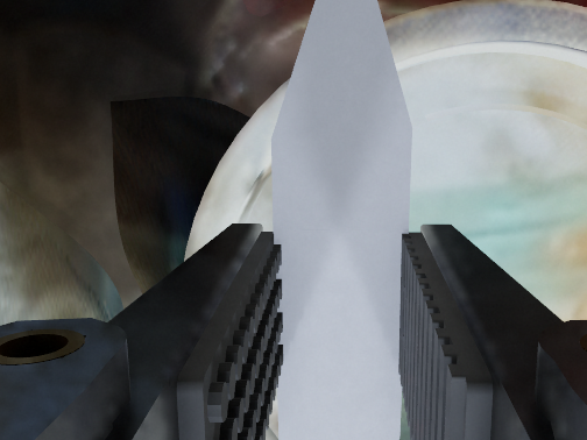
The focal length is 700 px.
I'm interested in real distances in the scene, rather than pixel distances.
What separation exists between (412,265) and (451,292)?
12mm

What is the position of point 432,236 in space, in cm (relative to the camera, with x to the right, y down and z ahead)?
(1.9, 0.2, 9.5)

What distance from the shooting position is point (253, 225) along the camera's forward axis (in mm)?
104

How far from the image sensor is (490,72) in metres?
0.13

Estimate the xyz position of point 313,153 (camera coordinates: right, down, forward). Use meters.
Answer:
(0.003, -0.010, 0.101)

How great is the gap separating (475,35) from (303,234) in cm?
4.7

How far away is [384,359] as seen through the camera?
0.347 ft

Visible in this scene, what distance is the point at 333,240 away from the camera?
0.10 meters

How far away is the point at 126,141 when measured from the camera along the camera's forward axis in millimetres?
229

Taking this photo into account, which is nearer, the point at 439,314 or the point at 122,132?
the point at 439,314

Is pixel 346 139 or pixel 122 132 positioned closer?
pixel 346 139

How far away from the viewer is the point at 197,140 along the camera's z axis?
225 mm

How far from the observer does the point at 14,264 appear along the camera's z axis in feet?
0.74

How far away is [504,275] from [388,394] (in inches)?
1.53

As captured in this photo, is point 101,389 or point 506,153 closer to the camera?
point 101,389

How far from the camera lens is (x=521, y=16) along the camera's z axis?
11.7cm
